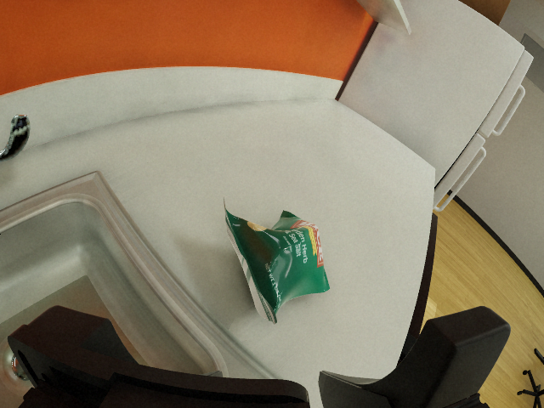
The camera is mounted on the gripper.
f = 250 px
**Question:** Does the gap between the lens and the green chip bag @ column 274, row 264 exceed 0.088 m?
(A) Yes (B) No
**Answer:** A

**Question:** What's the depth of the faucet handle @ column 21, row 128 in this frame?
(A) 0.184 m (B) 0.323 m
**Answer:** A

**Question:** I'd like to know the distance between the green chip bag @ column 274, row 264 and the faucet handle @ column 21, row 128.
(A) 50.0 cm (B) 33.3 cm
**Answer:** B

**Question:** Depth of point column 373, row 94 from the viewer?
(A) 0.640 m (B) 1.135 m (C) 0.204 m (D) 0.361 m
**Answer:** B

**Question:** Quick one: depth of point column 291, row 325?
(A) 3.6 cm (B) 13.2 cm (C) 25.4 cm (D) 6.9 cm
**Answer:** C

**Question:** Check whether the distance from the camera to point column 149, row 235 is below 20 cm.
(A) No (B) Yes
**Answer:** A

